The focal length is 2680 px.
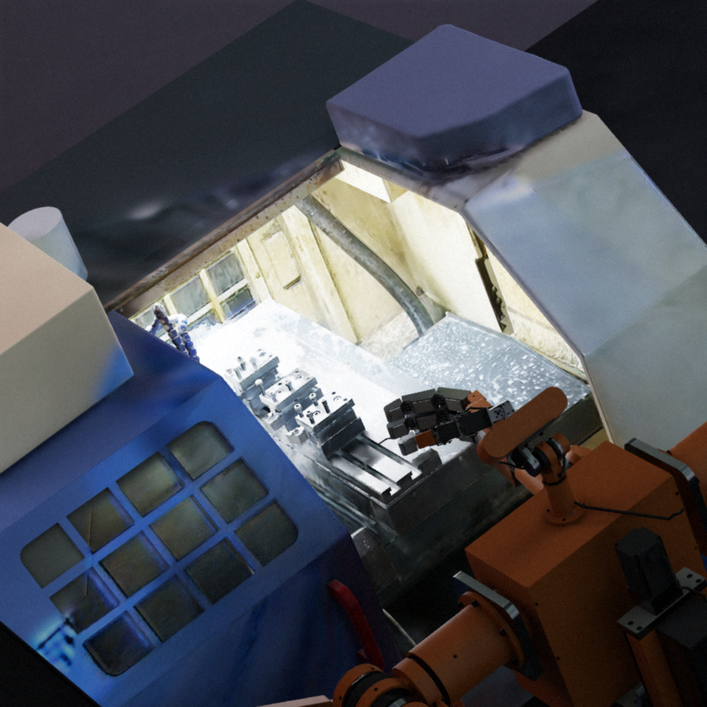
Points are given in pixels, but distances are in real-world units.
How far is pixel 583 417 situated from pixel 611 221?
1.770ft

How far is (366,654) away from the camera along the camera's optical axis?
4.441 metres

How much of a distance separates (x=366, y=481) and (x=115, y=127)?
968 mm

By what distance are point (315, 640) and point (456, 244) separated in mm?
1351

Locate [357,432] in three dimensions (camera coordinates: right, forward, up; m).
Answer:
(0.007, 4.923, -0.145)

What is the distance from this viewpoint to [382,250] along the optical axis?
572.3cm

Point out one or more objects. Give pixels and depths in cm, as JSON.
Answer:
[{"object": "metal block", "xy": [335, 431], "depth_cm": 489.5}, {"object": "blue-grey box", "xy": [476, 84], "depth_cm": 475.4}]

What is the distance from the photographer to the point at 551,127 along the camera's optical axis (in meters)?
4.718

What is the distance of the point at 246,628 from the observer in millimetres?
4336

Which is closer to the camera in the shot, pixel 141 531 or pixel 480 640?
pixel 480 640

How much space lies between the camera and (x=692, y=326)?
184.84 inches

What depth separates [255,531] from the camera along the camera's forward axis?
4.376m

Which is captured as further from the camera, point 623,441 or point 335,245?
point 335,245

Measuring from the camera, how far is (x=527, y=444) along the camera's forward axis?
13.089 feet

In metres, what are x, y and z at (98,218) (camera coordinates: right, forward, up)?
(-0.478, 5.016, 0.253)

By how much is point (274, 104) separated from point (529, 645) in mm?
1530

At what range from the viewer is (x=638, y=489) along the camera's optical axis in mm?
4039
